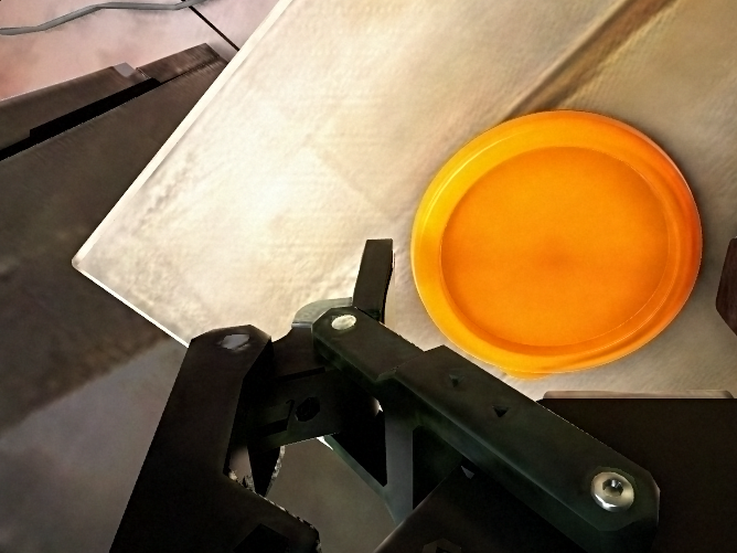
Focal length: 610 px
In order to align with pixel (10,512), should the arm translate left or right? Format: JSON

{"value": "left"}

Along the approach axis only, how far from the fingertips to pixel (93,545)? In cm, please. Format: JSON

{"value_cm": 7.8}

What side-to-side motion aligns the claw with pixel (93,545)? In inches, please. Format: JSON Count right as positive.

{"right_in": -8.5}

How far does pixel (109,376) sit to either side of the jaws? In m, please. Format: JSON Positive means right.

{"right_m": -0.251}

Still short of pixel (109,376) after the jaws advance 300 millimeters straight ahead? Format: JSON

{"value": false}

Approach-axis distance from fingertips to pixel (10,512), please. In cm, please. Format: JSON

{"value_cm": 7.3}

